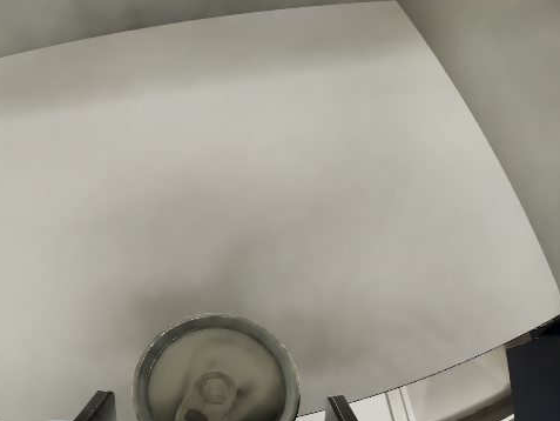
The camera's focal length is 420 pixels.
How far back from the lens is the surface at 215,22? about 35.4 centimeters
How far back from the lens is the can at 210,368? about 13.2 centimeters
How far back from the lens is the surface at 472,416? about 90.0 centimeters
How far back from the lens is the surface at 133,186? about 27.4 centimeters
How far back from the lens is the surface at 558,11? about 20.2 centimeters
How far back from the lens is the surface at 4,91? about 30.3 centimeters
